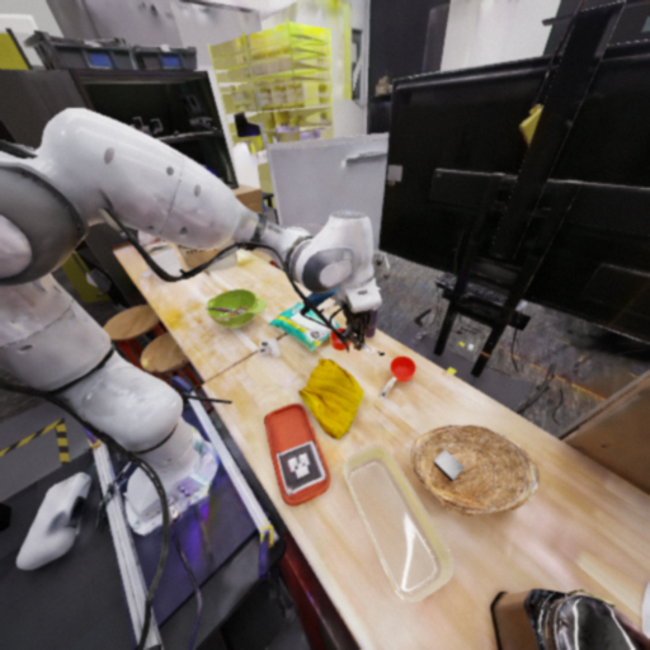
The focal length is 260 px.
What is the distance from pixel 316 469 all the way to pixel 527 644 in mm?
399

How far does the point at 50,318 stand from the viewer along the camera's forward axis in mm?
323

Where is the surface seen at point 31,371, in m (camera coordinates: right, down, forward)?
(-0.380, 0.060, 0.332)

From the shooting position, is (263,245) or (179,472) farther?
(179,472)

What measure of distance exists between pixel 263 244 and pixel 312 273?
120mm

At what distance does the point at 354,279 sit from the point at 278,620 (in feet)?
4.48

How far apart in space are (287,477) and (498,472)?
466 millimetres

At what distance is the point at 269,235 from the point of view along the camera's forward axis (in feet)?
1.65

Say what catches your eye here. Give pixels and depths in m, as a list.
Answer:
- white rounded gadget (60, 533): 0.581 m
- wicker basket (523, 452): 0.543 m
- red tub lid (286, 424): 0.696 m
- clear plastic container (414, 543): 0.493 m
- green bowl (245, 300): 1.088 m
- yellow cloth (335, 385): 0.709 m

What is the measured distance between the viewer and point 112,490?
2.103 feet

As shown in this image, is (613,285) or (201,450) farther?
(613,285)

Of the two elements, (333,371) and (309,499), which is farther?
(333,371)

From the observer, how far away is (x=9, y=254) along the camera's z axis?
0.724 ft

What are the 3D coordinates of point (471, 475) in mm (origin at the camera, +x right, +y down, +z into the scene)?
(317, 325, 554)

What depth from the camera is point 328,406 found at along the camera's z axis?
0.71 meters

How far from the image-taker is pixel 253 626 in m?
1.00

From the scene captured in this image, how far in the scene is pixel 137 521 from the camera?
0.60 m

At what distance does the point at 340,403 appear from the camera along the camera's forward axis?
0.70 m
